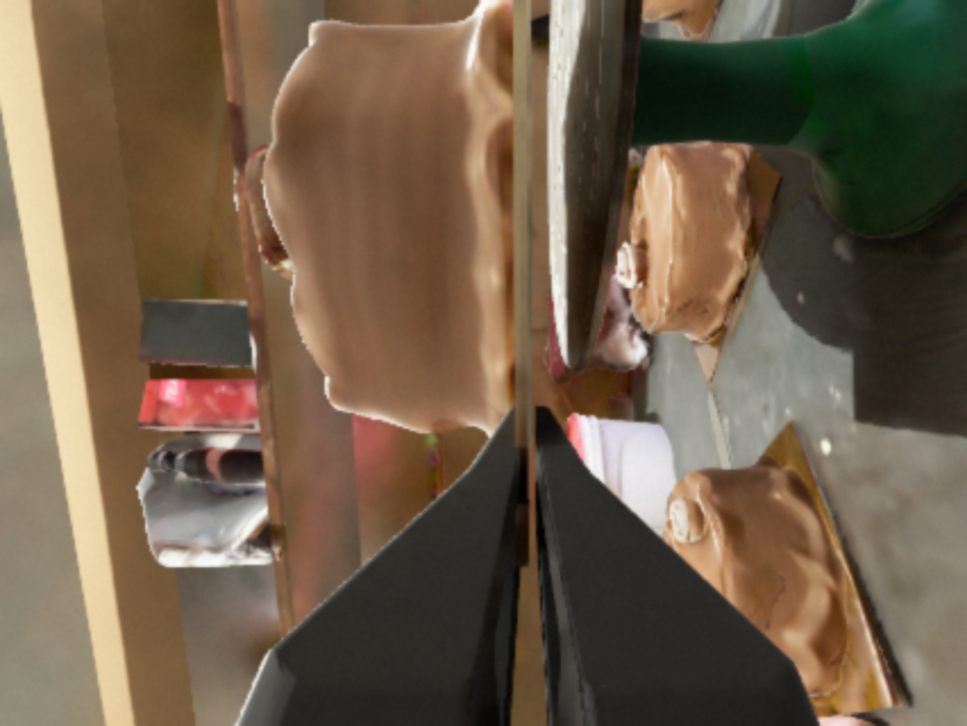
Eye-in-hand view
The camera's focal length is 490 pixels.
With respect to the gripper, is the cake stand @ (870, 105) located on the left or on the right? right
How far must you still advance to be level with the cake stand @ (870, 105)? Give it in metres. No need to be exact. 0.16
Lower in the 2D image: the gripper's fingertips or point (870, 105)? the gripper's fingertips
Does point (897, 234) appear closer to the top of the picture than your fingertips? yes
